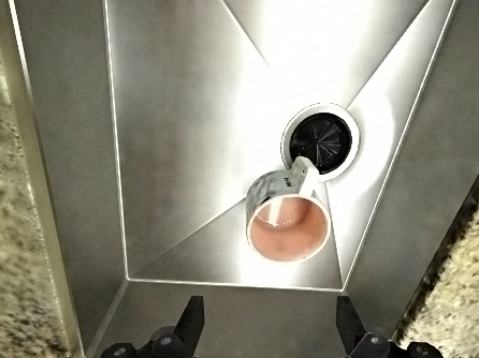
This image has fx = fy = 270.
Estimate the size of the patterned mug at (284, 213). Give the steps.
Real size ≈ 12.5 cm
Edge pixels: (274, 170), (296, 262)
Size in the image = √((296 - 274)² + (262 - 170)²) = 95 px
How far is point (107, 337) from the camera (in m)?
0.350
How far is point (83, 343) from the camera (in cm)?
31.2
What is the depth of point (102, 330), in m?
0.356
